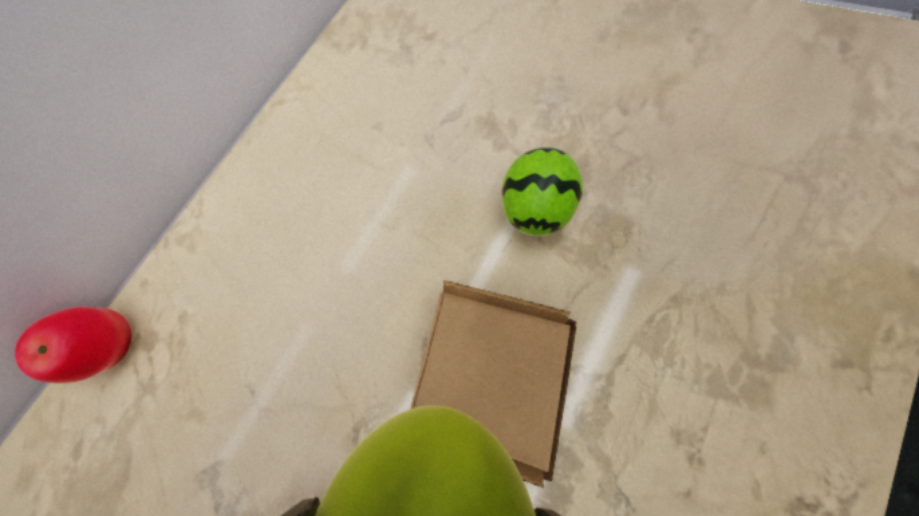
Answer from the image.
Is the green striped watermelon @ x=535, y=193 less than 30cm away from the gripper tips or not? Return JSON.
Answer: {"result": true}
